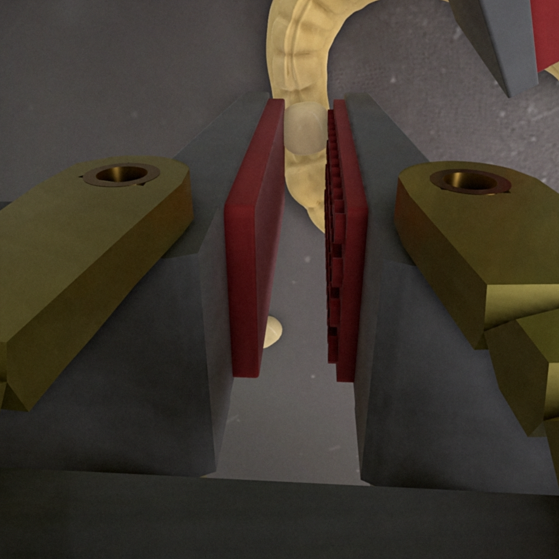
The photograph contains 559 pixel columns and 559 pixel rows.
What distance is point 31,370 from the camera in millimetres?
25

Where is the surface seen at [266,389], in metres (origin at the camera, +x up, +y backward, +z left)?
(-0.033, -0.161, 0.004)

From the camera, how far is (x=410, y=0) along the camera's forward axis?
0.109m

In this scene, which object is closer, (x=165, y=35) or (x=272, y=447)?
(x=165, y=35)

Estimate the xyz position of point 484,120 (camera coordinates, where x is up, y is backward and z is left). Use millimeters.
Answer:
(35, -120, -46)

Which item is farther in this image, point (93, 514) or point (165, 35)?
point (165, 35)

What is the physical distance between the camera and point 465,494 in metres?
0.022

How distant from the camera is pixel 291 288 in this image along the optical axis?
14.3cm

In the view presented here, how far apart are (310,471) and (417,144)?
0.109 metres

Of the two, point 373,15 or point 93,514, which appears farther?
point 373,15

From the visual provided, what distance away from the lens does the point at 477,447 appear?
0.154ft

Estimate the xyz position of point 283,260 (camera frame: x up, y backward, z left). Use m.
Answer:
(0.005, -0.139, -0.001)

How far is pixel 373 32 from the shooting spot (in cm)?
11.2

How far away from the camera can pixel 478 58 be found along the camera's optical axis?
4.48 inches

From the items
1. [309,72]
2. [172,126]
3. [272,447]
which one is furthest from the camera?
[272,447]

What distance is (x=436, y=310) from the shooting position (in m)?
0.041

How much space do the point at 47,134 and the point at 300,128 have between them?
6.6 cm

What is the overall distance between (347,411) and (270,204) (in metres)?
0.105

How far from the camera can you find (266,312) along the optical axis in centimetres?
7.0

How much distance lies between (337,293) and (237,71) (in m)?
0.075

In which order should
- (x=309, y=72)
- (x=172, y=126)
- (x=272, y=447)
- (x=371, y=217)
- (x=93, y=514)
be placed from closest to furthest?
(x=93, y=514), (x=371, y=217), (x=309, y=72), (x=172, y=126), (x=272, y=447)

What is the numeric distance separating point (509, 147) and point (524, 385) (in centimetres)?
11.2

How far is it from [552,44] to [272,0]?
5.7 centimetres
